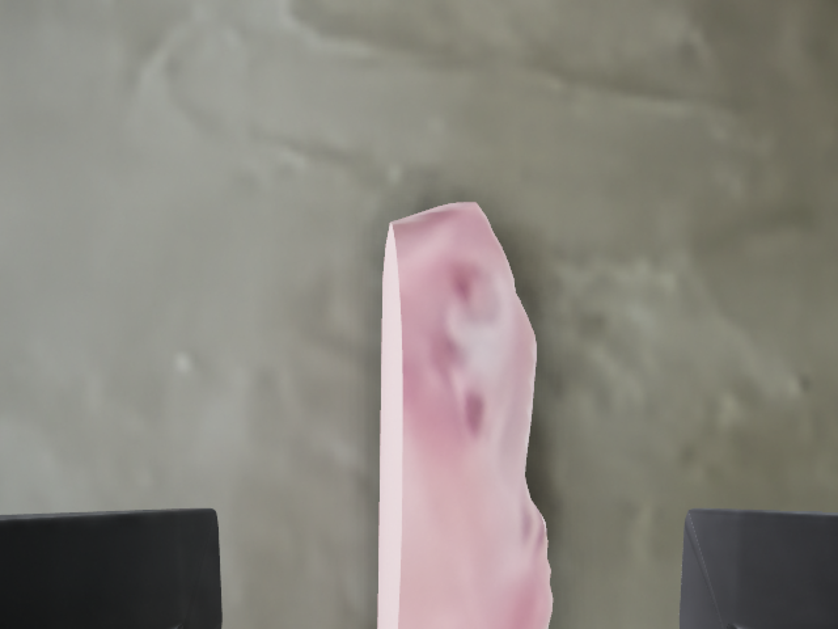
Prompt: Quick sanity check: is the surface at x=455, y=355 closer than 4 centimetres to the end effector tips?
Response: no

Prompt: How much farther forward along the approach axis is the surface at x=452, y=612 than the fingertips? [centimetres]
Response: 3.3 centimetres

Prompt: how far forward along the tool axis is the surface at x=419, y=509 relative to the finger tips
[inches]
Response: 1.3 inches

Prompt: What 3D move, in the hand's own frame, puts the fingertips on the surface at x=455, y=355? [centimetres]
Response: 0.2 centimetres to the right / 1.1 centimetres up / 4.9 centimetres forward

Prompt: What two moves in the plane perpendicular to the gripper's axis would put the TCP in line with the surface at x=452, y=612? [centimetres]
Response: 0.1 centimetres to the right / 2.2 centimetres down

